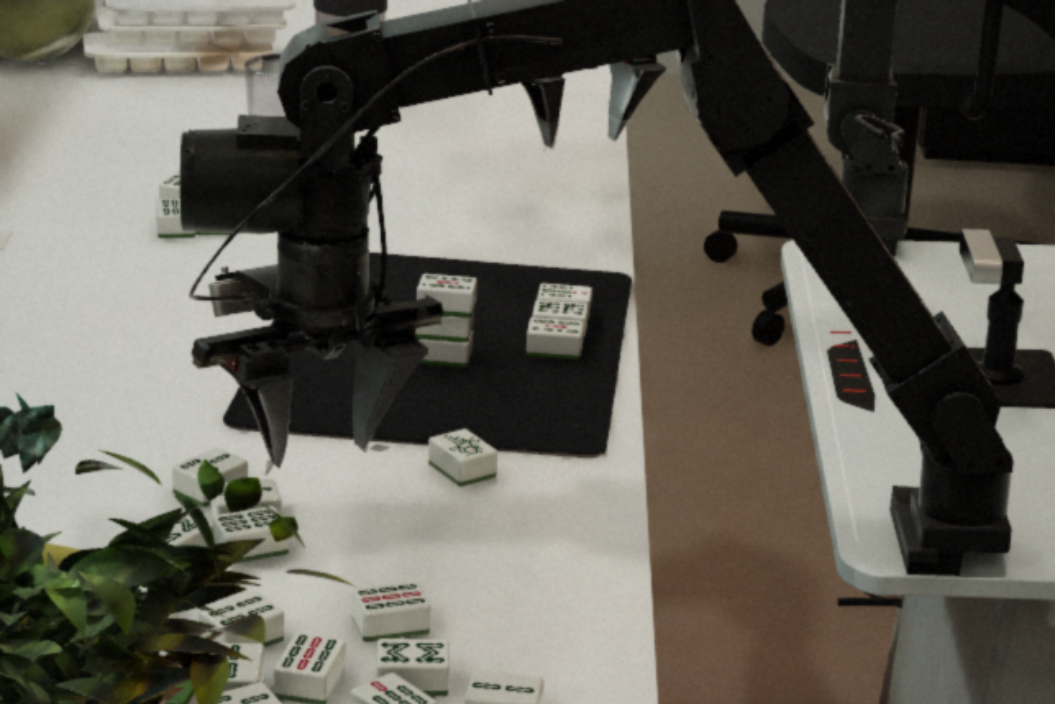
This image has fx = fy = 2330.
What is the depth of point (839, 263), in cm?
149.0
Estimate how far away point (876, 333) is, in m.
1.513
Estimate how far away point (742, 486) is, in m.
3.355
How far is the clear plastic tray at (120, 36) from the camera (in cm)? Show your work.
Physical size ≈ 18.8 cm
Edge pixels: (98, 24), (275, 32)
Size in pixels = √((275 - 98)² + (32 - 24)²) = 177 px
Distance from the camera = focal length × physical size / size in pixels = 2330 × 18.8 / 177 = 247.5 cm
